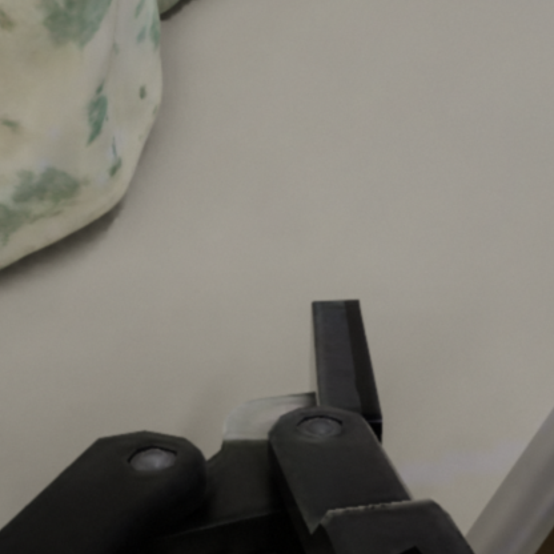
I need to know which of the spot at pixel (x=3, y=63) and the spot at pixel (x=373, y=133) is farther from the camera. spot at pixel (x=373, y=133)
The spot at pixel (x=231, y=60) is how far from the camera, in inches? 10.4
What's the straight distance from the spot at pixel (x=55, y=284) over to the spot at pixel (x=3, y=63), in inches? 3.0
Am I right that the spot at pixel (x=55, y=284) is closer to the camera than the spot at pixel (x=360, y=458), or not? No
